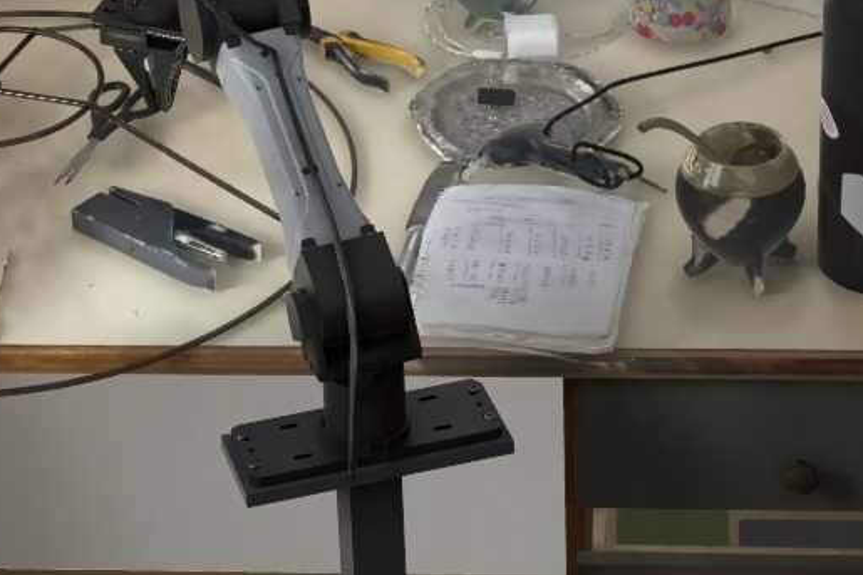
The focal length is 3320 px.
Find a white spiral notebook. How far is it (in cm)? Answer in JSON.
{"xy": [483, 275], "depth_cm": 269.9}
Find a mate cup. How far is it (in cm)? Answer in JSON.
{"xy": [771, 173], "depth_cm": 262.8}
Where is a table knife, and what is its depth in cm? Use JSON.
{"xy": [413, 247], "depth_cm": 273.4}
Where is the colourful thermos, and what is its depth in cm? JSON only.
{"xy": [672, 2], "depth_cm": 301.4}
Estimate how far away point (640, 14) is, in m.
3.04
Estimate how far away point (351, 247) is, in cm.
248.6
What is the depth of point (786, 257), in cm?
271.3
